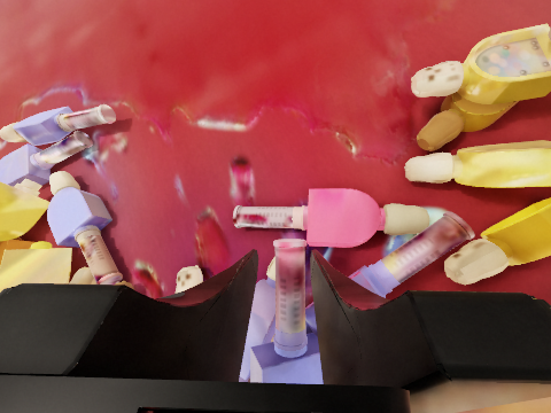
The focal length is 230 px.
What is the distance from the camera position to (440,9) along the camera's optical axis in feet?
0.858

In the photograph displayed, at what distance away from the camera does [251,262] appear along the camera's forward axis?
0.127 m

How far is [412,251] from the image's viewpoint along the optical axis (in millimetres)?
157

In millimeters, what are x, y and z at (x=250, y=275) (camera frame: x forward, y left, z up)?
(125, 12, -37)

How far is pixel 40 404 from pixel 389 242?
22.3 cm

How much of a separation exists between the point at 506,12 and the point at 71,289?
414mm

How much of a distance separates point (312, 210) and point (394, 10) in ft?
0.908

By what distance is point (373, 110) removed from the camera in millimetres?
247

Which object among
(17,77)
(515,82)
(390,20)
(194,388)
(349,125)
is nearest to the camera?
(194,388)

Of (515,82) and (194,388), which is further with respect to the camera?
(515,82)

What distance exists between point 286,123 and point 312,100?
41 millimetres

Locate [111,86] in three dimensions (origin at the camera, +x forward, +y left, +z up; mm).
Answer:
(366, 245, 182)

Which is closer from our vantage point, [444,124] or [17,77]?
[444,124]

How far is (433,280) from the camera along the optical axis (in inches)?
7.48

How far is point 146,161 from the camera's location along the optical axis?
307mm

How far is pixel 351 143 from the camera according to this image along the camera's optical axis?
243mm

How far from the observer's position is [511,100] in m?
0.187

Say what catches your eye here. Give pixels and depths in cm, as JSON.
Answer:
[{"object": "purple toy", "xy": [32, 132], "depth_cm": 31.7}, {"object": "yellow toy", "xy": [8, 208], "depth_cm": 28.6}, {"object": "pink toy", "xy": [342, 205], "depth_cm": 20.0}]
